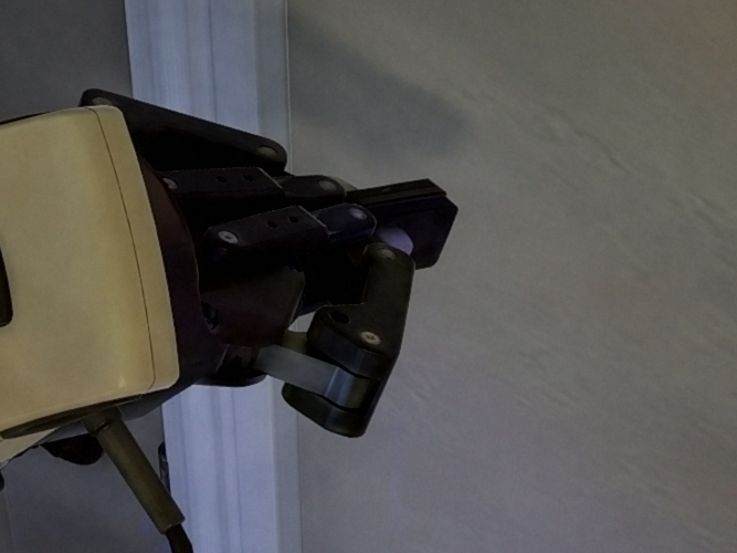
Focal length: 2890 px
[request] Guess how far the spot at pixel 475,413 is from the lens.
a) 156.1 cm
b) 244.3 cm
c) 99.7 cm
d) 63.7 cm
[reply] c)
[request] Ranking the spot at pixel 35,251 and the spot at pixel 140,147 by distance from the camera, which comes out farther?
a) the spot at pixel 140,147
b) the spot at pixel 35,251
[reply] a)
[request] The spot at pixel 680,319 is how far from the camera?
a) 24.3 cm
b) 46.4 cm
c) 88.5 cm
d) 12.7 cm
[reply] c)
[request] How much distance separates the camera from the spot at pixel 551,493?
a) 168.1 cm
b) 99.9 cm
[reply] b)
